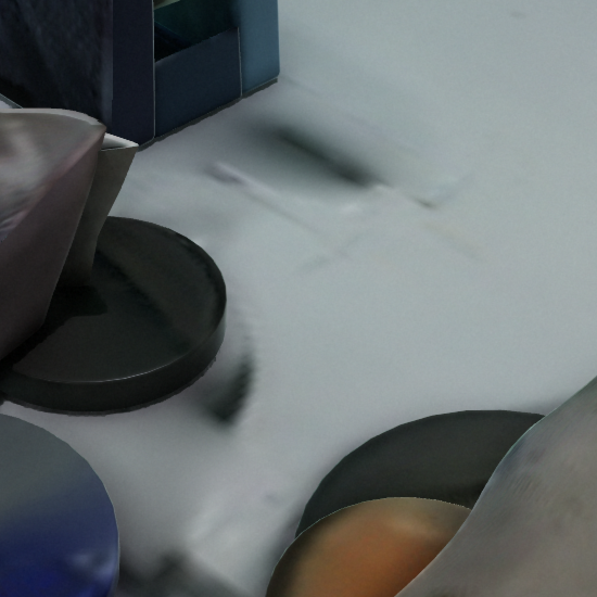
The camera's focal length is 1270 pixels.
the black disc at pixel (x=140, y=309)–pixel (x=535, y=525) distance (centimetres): 10
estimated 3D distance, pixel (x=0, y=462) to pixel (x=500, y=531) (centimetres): 9
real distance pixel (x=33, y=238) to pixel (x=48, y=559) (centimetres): 5
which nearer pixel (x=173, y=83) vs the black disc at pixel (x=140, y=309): black disc at pixel (x=140, y=309)
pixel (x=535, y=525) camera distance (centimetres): 19
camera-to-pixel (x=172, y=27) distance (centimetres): 35
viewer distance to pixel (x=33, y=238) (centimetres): 22
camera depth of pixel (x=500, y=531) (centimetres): 19
